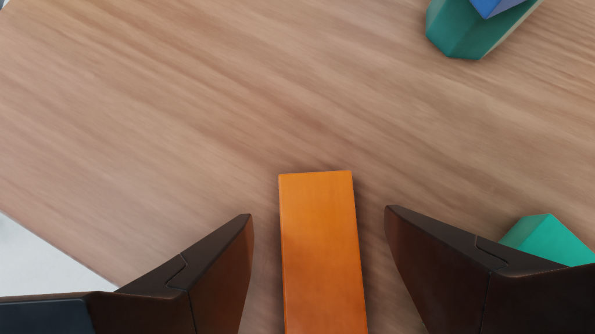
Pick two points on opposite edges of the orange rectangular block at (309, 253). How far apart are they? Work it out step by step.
True span ≈ 2.7 cm
Opposite edges: (281, 255), (359, 251)
Span in the image = √((359 - 281)² + (255 - 251)²) = 78 px
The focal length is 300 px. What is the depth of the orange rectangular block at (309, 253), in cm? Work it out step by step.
Depth = focal length × true span / span in the image = 300 × 2.7 / 78 = 10.4 cm
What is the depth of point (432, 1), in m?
0.140
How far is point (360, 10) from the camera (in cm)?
14.9
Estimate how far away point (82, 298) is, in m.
0.034
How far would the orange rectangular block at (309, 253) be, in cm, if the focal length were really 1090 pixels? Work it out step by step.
Depth = focal length × true span / span in the image = 1090 × 2.7 / 78 = 37.7 cm
